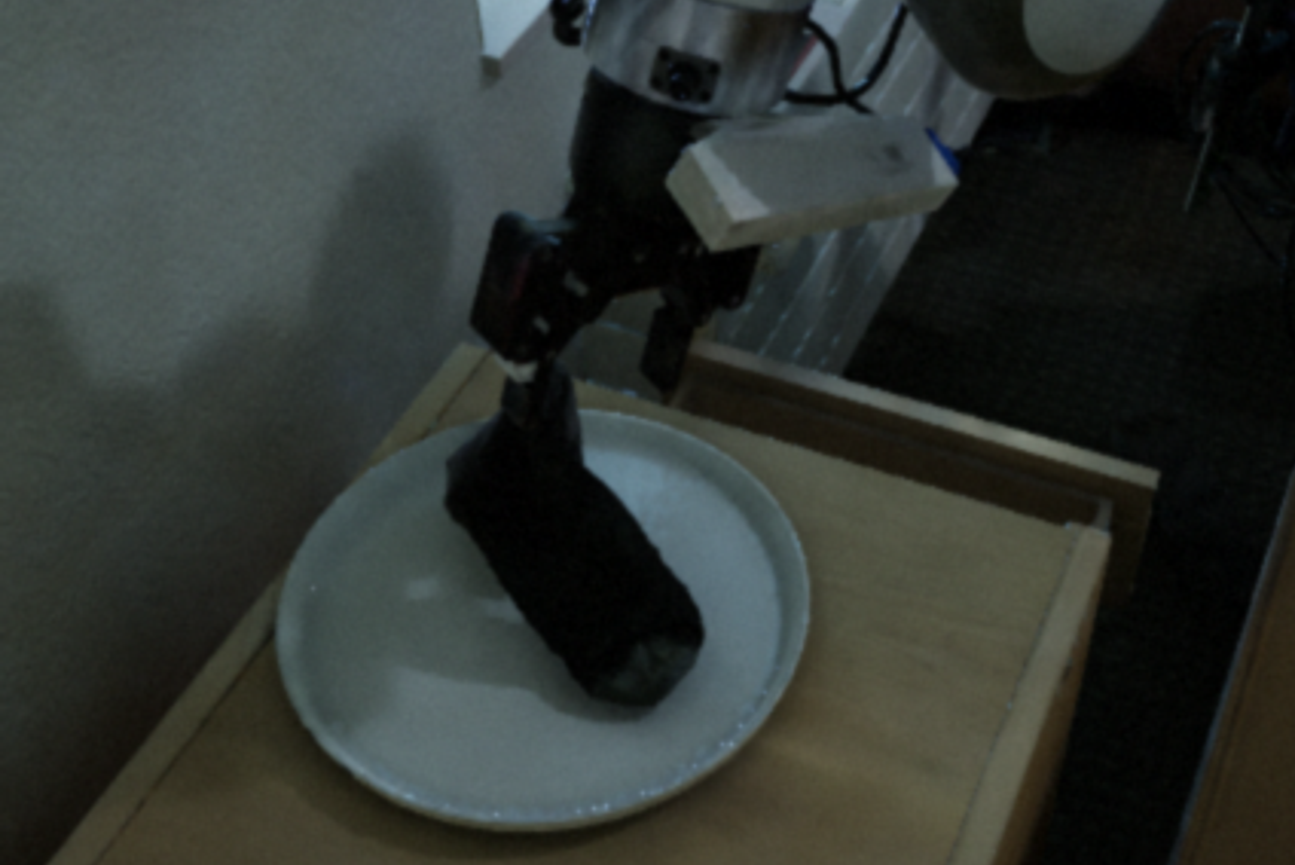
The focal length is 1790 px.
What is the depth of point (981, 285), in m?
2.19
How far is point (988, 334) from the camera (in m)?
2.12
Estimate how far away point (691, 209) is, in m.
0.67
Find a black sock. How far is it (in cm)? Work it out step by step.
Location: (655, 640)
Edges: (493, 415), (655, 708)
Apparent span = sqrt((655 - 493)^2 + (708 - 415)^2) = 335 px
Real span ≈ 16.2 cm
Depth = focal length * real span / apparent span = 1790 * 16.2 / 335 = 86.6 cm
